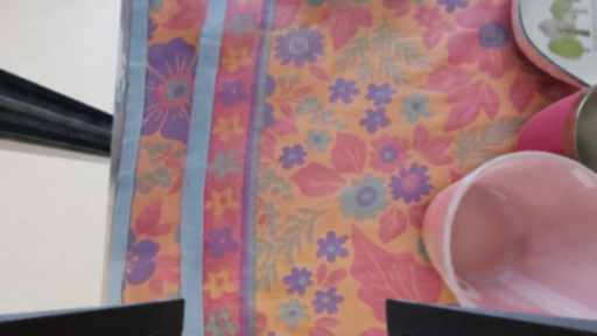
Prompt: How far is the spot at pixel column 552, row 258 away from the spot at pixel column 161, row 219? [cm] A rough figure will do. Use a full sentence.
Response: Taking depth into account, the spot at pixel column 552, row 258 and the spot at pixel column 161, row 219 are 37 cm apart.

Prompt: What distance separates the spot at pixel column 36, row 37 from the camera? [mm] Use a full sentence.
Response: Measured from the camera, the spot at pixel column 36, row 37 is 1021 mm away.

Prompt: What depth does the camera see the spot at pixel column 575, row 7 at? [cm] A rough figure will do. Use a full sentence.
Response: Looking through the camera, the spot at pixel column 575, row 7 is about 24 cm away.

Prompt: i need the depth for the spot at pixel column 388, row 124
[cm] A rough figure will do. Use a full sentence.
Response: The range from the camera to the spot at pixel column 388, row 124 is 23 cm.

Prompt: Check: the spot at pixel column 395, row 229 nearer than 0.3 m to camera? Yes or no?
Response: Yes.

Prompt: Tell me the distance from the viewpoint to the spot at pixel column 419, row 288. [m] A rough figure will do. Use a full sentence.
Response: Measured from the camera, the spot at pixel column 419, row 288 is 0.21 m away.

